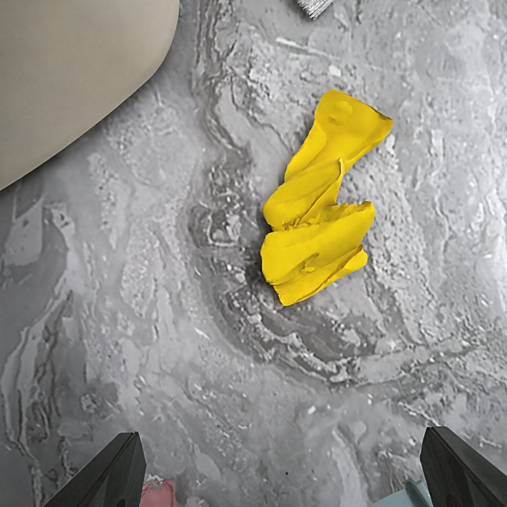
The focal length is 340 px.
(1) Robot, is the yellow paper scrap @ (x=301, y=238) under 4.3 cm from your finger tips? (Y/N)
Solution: N
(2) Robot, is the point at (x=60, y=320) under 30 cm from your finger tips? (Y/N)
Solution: Y
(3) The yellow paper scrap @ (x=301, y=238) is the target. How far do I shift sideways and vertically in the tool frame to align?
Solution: right: 0.9 cm and up: 3.9 cm
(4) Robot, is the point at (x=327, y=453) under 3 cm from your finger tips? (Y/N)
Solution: N
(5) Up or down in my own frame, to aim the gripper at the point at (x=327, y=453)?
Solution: down
